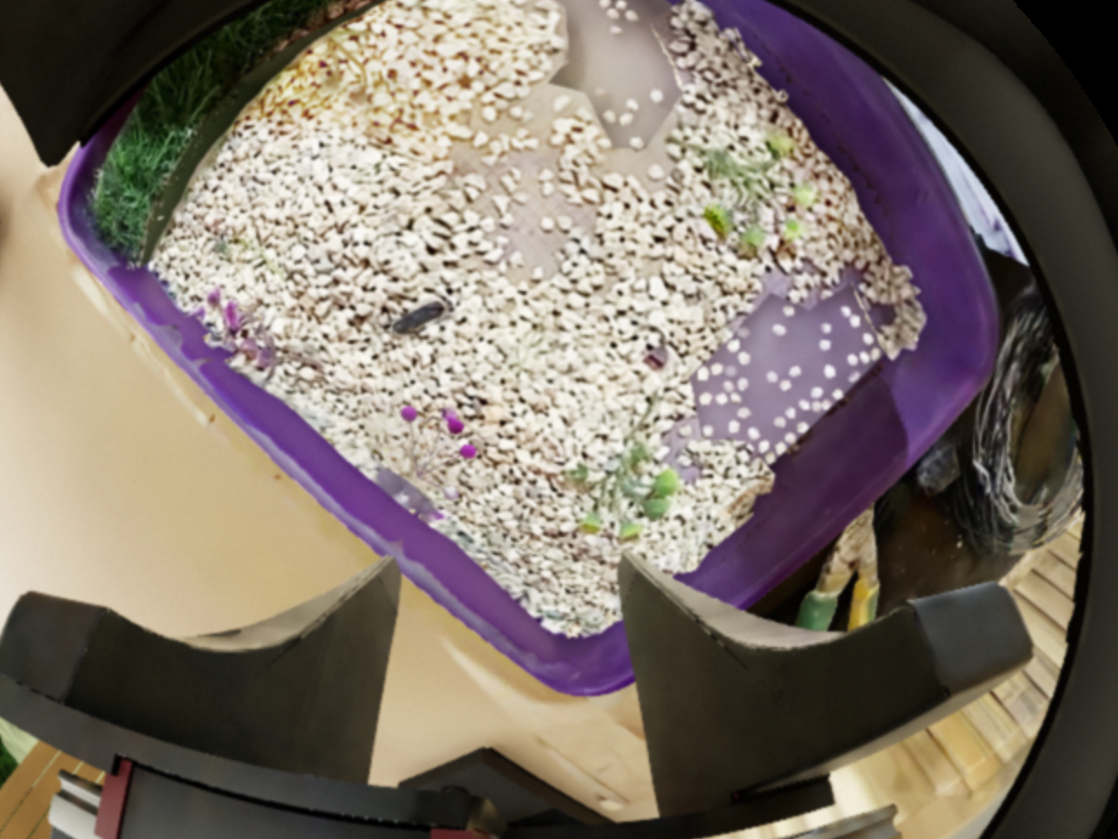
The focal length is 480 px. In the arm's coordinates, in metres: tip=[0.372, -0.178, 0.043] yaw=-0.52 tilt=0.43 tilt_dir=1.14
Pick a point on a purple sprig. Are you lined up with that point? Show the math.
Purple sprig: at (447, 414)
Where the gripper would land: (511, 506)
Gap right in the image ≈ -0.020 m
Gap up in the image ≈ 0.035 m
Image right, in the arm's axes = (cos(yaw), sin(yaw)) = (cos(-0.52), sin(-0.52)) = (0.868, -0.497)
Image up, in the arm's axes = (-sin(yaw), cos(yaw)) = (0.497, 0.868)
Move = gap right × image right + gap up × image up = -0.020 × (0.868, -0.497) + 0.035 × (0.497, 0.868) = (0.000, 0.040) m
Goal = tip + move = (0.372, -0.178) + (0.000, 0.040) = (0.372, -0.138) m
Length of the move = √(0.000² + 0.040²) = 0.040 m
Lined up (within 0.02 m)? 0.040 ≥ 0.02, so no
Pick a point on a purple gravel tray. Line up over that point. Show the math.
Purple gravel tray: at (906, 410)
Where the gripper would land: (511, 506)
Gap right in the image ≈ 0.146 m
Gap up in the image ≈ 0.042 m
Image right, in the arm's axes = (cos(yaw), sin(yaw)) = (cos(-0.52), sin(-0.52)) = (0.868, -0.497)
Image up, in the arm's axes = (-sin(yaw), cos(yaw)) = (0.497, 0.868)
Move = gap right × image right + gap up × image up = 0.146 × (0.868, -0.497) + 0.042 × (0.497, 0.868) = (0.148, -0.036) m
Goal = tip + move = (0.372, -0.178) + (0.148, -0.036) = (0.520, -0.214) m
Length of the move = √(0.148² + (-0.036)²) = 0.152 m
Lined up to begin with (within 0.02 m)? 0.152 ≥ 0.02, so no
